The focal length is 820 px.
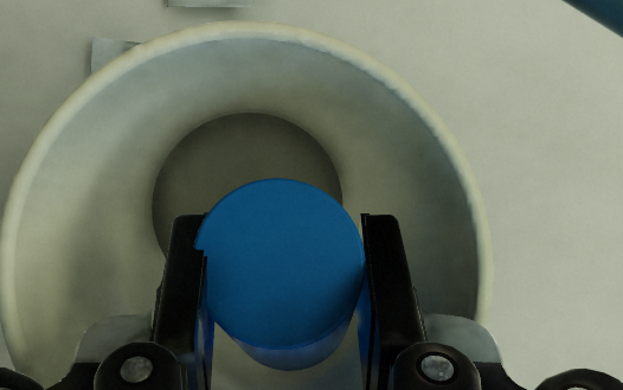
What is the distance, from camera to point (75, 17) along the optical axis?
0.252 meters

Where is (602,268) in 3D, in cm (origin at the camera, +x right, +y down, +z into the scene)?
(9.3, 2.3, 26.6)

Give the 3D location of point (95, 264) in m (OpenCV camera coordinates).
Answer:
(-0.050, 0.016, 0.188)

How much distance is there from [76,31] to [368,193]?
0.354ft

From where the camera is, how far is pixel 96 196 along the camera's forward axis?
0.610ft

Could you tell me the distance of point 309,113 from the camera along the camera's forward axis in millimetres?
218

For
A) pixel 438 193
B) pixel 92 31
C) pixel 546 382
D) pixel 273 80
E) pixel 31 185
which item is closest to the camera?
pixel 546 382

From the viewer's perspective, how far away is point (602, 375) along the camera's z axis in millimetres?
116

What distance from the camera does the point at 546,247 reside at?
26.5 cm

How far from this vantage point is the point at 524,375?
0.877 ft

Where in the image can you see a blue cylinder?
(284, 283)

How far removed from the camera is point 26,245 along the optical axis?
0.482 ft

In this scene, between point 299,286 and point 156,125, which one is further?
point 156,125

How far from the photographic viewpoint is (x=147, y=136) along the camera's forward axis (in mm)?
204

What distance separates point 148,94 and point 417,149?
5.6 centimetres

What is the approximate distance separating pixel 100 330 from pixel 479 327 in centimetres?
6.0

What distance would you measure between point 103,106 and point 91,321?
0.169 ft
